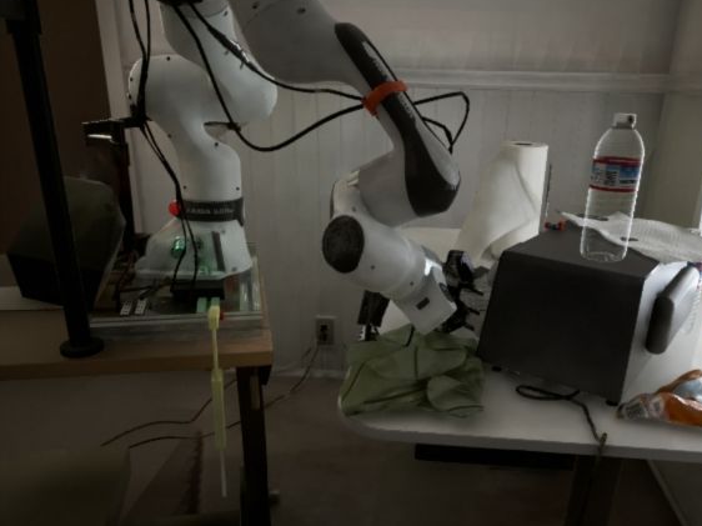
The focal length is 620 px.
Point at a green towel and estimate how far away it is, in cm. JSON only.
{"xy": [419, 367], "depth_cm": 85.4}
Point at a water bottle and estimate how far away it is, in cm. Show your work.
Location: (602, 234)
Edges: (601, 262), (624, 123)
Span in pixels = sqrt((624 - 601)^2 + (262 - 123)^2) = 141 px
Physical span: about 18.2 cm
Distance from the camera = focal length * physical span / span in pixels = 620 * 18.2 / 141 = 80.0 cm
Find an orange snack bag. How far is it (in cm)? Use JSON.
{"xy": [665, 407], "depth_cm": 85.0}
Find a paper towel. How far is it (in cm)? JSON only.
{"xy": [675, 244], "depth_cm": 97.8}
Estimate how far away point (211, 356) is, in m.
1.016
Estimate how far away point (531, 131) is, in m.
2.223
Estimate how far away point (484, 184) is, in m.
1.505
